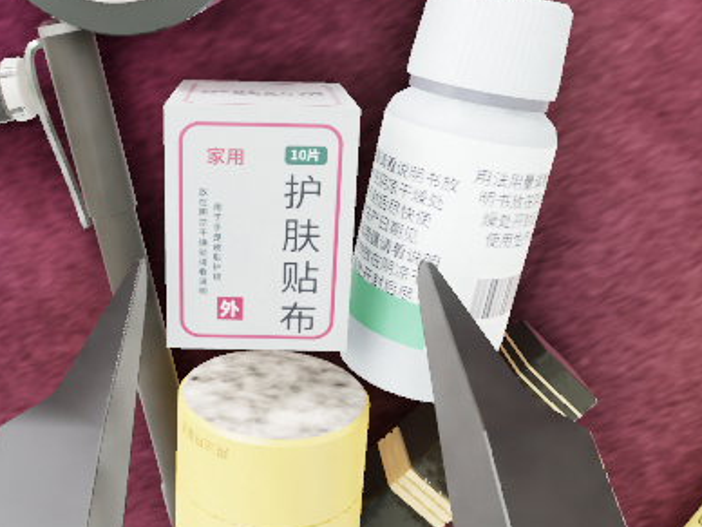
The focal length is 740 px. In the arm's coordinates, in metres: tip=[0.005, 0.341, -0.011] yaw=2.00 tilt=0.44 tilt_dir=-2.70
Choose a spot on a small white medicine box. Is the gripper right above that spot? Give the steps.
Small white medicine box: pixel (243, 247)
Spot straight below the gripper: (279, 231)
Gap right in the image ≈ -0.007 m
Gap up in the image ≈ -0.002 m
Image right, in the arm's axes = (cos(yaw), sin(yaw)) = (cos(2.00), sin(2.00)) = (-0.416, 0.909)
Image up, in the arm's axes = (-sin(yaw), cos(yaw)) = (-0.909, -0.416)
Move = gap right × image right + gap up × image up = -0.007 × (-0.416, 0.909) + (-0.002) × (-0.909, -0.416) = (0.005, -0.006) m
Goal = tip + move = (0.005, 0.341) + (0.005, -0.006) = (0.010, 0.335) m
Distance to move = √(0.005² + (-0.006)²) = 0.008 m
Lined up (within 0.02 m)? 0.008 < 0.02, so yes
